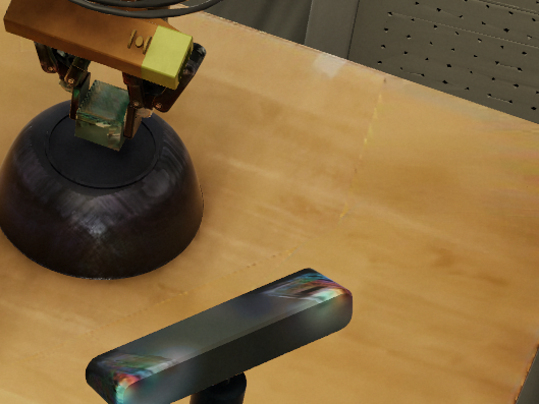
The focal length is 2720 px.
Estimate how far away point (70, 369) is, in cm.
210.0
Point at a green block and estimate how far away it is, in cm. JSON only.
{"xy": [98, 111], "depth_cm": 211.1}
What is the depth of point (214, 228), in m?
2.196
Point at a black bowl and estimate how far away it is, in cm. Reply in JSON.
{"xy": [64, 186], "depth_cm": 213.0}
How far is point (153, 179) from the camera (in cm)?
213.9
